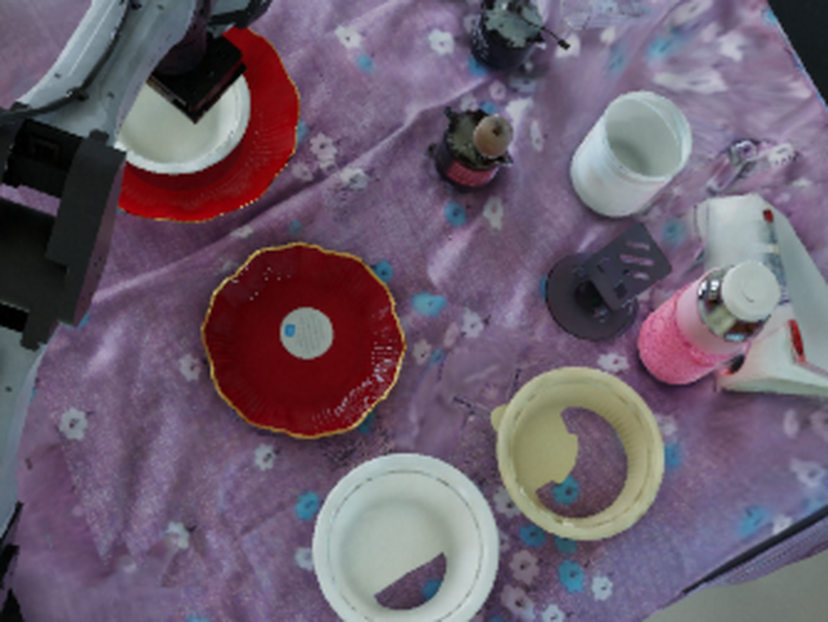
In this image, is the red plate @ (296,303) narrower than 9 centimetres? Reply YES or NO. NO
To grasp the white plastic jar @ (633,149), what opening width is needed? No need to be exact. approximately 8 centimetres
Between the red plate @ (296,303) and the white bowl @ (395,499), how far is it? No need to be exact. approximately 20 centimetres
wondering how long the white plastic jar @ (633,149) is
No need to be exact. approximately 13 centimetres
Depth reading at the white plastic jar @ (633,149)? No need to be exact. approximately 135 centimetres
